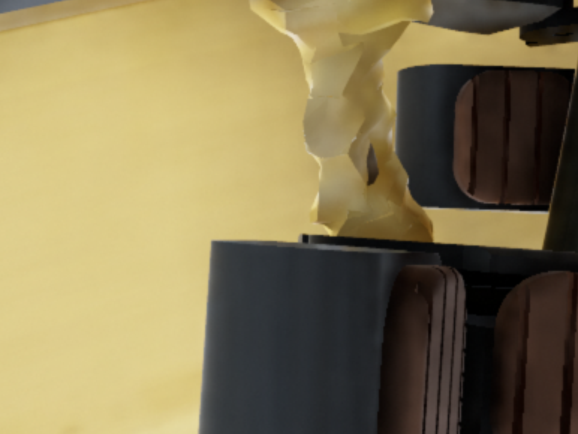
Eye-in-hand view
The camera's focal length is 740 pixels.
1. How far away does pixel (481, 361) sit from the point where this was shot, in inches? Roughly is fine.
3
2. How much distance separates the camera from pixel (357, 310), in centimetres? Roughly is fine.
4
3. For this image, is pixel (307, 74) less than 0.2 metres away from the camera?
yes
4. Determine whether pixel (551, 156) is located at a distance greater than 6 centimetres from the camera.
yes
